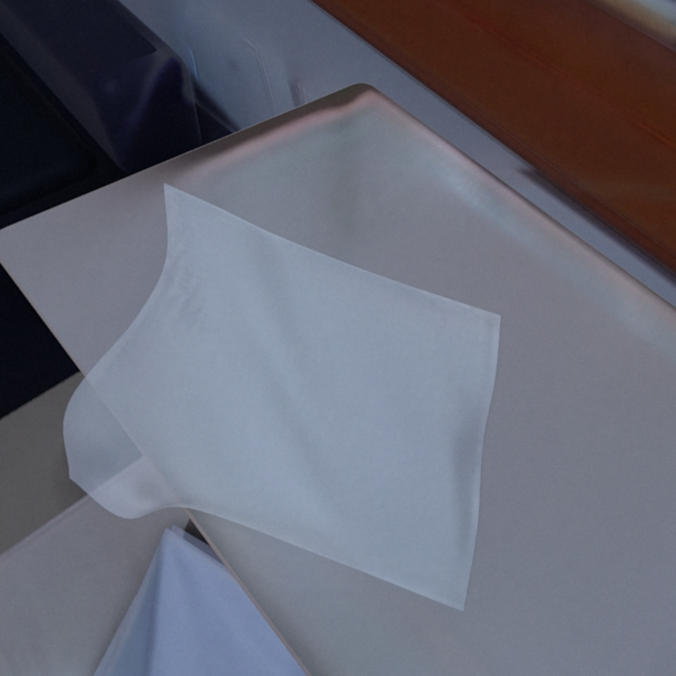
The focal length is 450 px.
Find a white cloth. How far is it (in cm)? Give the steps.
Position in the image: (295, 433)
Opposite edges: (117, 340), (480, 483)
Size in pixels = √((480 - 117)² + (483 - 340)²) = 390 px
True size ≈ 11.6 cm
Depth = focal length × true size / size in pixels = 450 × 11.6 / 390 = 13.4 cm
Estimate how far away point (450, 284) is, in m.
0.164
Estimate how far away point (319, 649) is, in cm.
10.9
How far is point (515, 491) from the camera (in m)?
0.130
